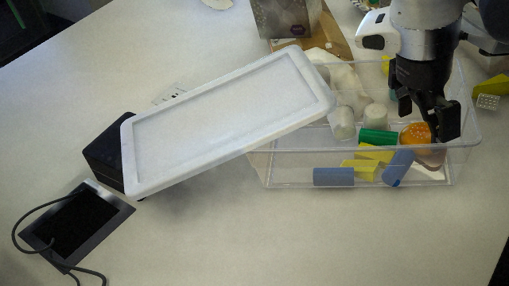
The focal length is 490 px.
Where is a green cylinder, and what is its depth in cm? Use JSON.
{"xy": [374, 137], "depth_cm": 79.2}
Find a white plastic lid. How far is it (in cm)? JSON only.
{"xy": [158, 137], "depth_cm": 78.3}
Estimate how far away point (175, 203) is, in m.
0.804
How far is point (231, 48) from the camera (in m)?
1.109
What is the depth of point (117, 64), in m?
1.142
